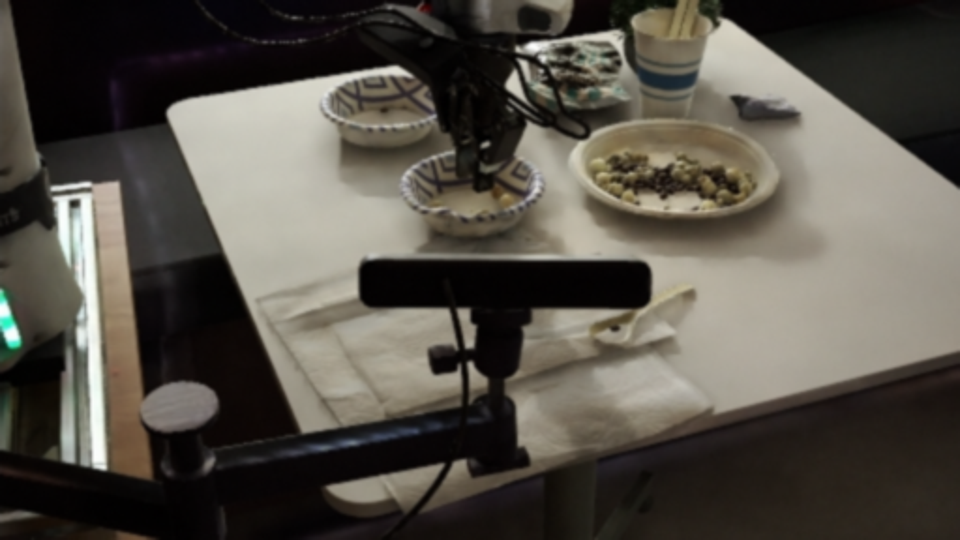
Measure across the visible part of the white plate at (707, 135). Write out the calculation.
Real span ≈ 22.4 cm
Edges: (570, 169), (779, 169)
Span in the image = 779 - 570 = 209 px
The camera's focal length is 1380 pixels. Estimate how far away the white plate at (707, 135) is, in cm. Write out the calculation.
Depth = focal length · real span / span in the image = 1380 · 22.4 / 209 = 147.9 cm
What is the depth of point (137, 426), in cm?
117.3
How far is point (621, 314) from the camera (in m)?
1.278
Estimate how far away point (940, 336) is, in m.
1.250
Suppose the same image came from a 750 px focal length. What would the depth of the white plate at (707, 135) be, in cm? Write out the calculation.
Depth = focal length · real span / span in the image = 750 · 22.4 / 209 = 80.4 cm
